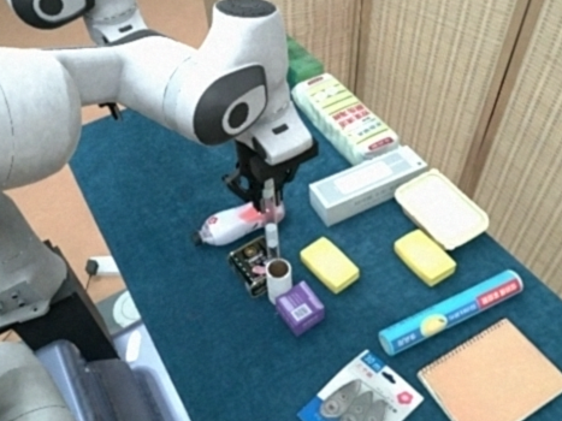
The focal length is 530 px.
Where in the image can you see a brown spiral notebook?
(501,372)

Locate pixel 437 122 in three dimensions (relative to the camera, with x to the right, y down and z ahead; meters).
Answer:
(0.497, -0.282, 1.672)

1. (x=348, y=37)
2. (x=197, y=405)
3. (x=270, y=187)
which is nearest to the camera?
(x=270, y=187)

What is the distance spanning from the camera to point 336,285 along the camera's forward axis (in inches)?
40.55

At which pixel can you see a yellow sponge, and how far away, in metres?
[431, 260], 1.054 metres

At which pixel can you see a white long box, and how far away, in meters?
(392,171), 1.175 meters

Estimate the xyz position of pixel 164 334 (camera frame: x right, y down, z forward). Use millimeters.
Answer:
(-225, 239, 1022)

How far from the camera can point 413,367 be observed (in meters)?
0.95

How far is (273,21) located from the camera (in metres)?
0.58

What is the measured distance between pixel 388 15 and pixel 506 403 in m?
1.14

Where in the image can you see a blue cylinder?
[478,303]

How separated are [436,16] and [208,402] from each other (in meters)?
1.16

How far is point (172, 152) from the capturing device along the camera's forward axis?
134.8 cm

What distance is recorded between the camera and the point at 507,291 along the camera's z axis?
100.0 centimetres

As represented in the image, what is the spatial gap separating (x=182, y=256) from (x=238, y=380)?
30.6 centimetres

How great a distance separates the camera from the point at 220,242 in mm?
1120

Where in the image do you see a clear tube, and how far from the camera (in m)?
(270, 218), 0.855 m

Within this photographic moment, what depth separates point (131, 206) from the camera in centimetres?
123.7

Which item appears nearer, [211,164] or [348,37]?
[211,164]

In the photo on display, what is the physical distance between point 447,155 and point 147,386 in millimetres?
1144

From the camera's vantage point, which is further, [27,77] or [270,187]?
[270,187]

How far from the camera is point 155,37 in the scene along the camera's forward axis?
1.993ft
